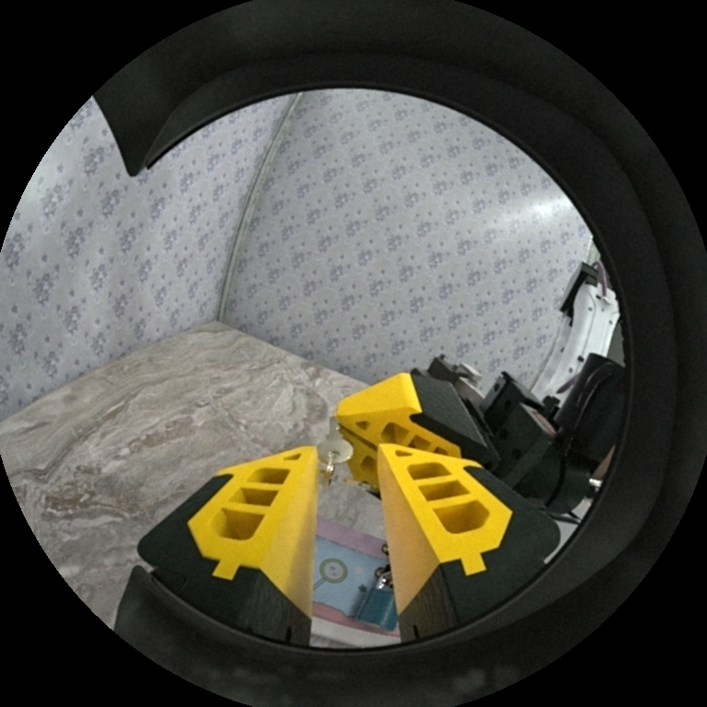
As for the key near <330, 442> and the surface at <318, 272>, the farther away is the surface at <318, 272>.
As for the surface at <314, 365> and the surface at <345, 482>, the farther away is the surface at <314, 365>.
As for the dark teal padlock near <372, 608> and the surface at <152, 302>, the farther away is the surface at <152, 302>.
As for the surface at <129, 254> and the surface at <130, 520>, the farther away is the surface at <129, 254>.
